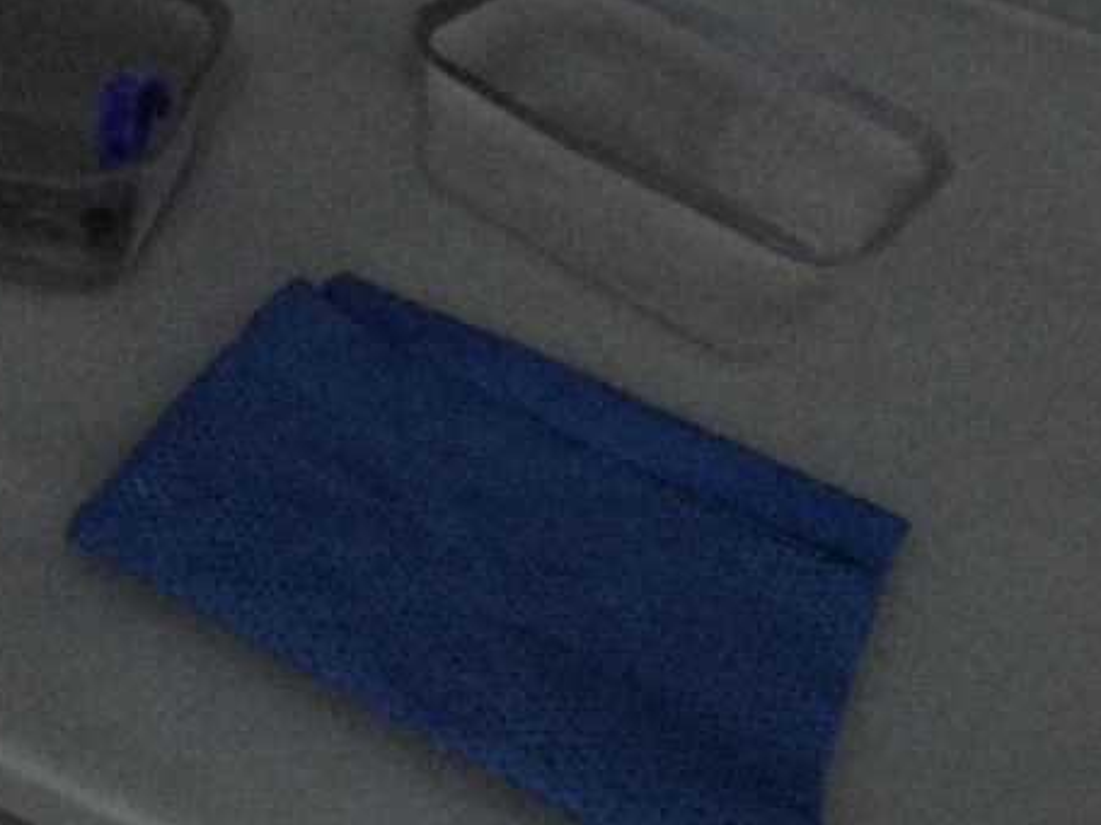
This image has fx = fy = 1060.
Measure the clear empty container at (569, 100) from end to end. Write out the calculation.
Physical size ~ 17.0 cm
Edges: (410, 24), (870, 260)
Apparent size = sqrt((870 - 410)**2 + (260 - 24)**2) = 517 px
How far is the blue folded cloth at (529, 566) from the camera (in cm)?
27.5
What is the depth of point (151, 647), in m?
0.256
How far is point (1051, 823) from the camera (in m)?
0.266
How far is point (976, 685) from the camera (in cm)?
28.8
